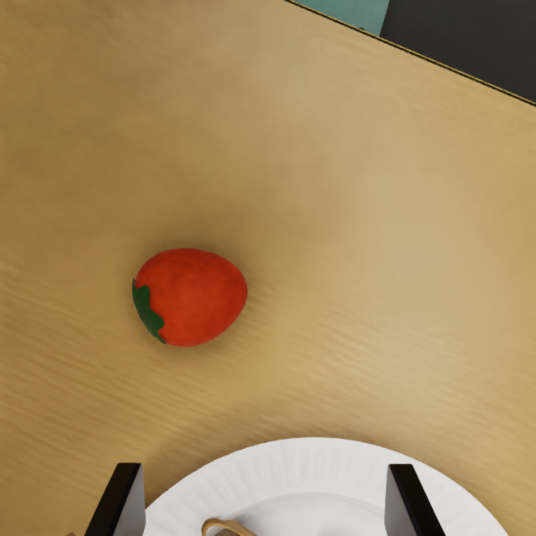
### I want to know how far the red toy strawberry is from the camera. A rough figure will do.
About 22 cm from the camera.

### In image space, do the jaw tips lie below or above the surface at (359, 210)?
In the picture, the jaw tips are below the surface at (359, 210).

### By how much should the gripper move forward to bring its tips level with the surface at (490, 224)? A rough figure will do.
Roughly 12 cm ahead of the tips.

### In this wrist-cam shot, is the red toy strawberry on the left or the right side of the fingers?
Left, that's it.

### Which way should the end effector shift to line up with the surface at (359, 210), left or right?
Going by the photo, right.

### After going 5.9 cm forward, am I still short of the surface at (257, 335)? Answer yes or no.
Yes

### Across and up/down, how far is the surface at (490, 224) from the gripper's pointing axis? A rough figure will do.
The sideways and vertical offset from the gripper's axis to the surface at (490, 224) is 11 cm right and 6 cm up.

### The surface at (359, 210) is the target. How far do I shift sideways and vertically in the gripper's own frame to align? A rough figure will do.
In gripper coordinates, pointing the fingers straight at the surface at (359, 210) calls for a shift of 5 cm right and 7 cm up.

